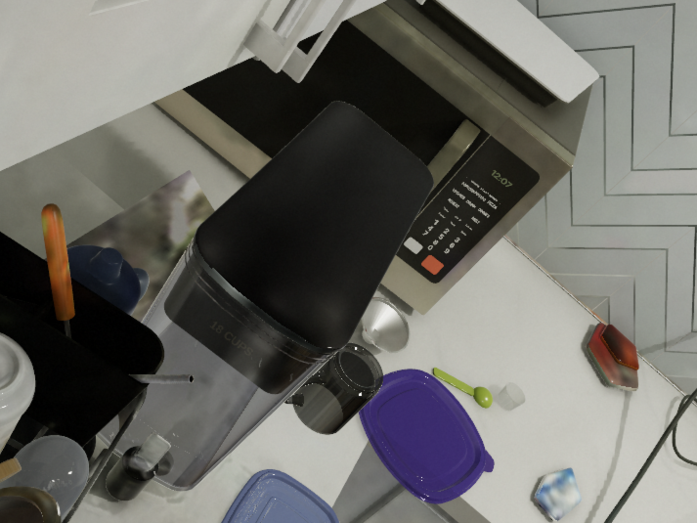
How far away does the point at (501, 1) sit from the point where this was shot?
[A] 115.5 centimetres [B] 63.3 centimetres

[A] 115.5 centimetres

distance from camera to the dispenser cover at pixel (357, 211)?
[A] 22.6 centimetres [B] 33.3 centimetres [C] 72.2 centimetres [D] 49.1 centimetres

[C] 72.2 centimetres

Give the depth of the point at (444, 3) relative to the camera.
[A] 99.3 centimetres [B] 188.3 centimetres

[A] 99.3 centimetres

Check if the point at (125, 136) is closer to camera than the point at (272, 278).
[A] No [B] Yes

[A] No

Please determine how far apart the point at (444, 3) and the dispenser cover at pixel (357, 211) are.
[A] 41.1 centimetres [B] 20.3 centimetres

[A] 41.1 centimetres

What's the distance between the point at (125, 136) and the point at (501, 1)?
[A] 58.7 centimetres [B] 9.0 centimetres [C] 16.9 centimetres [D] 31.5 centimetres

[A] 58.7 centimetres

